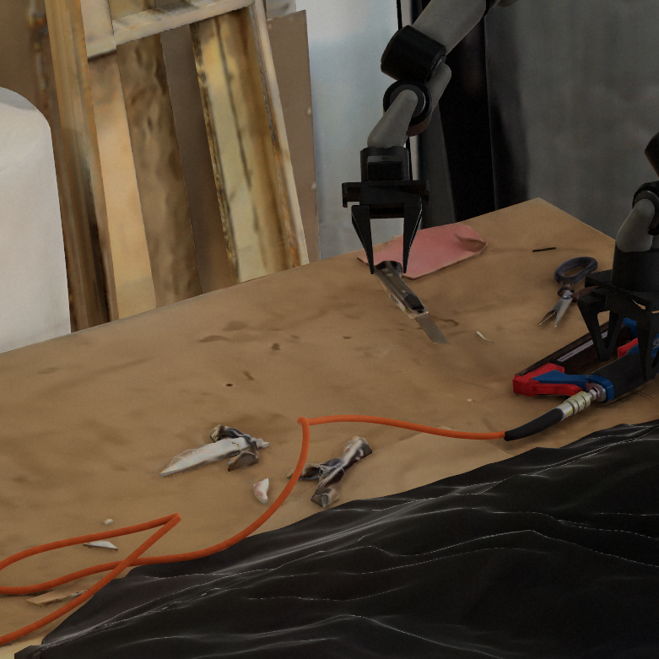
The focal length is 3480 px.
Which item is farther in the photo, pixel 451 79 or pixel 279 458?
pixel 451 79

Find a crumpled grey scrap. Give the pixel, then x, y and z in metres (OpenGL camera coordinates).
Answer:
[326,488], at (-0.004, -0.168, -3.668)

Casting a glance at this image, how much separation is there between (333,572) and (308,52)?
4.949 ft

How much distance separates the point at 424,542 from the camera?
3.393 meters

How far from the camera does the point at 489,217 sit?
4.337m

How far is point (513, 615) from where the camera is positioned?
3296 mm

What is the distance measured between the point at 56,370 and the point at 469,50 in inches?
58.18

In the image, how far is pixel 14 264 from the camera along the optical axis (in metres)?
4.103

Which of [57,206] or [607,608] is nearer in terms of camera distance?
[607,608]

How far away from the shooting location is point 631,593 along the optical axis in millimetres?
3303

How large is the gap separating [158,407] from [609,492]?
0.642 metres

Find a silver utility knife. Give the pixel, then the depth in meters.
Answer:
(407, 303), 3.968 meters

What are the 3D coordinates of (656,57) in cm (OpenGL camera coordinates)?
(46.2, 38.3, -491.2)

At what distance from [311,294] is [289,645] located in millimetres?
1013

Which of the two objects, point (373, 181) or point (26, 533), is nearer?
point (26, 533)

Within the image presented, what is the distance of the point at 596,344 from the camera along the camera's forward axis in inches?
152.57

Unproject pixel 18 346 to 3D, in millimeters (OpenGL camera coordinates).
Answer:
(-369, -20, -4142)

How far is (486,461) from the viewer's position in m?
3.728

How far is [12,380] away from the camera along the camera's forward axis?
3.974 metres
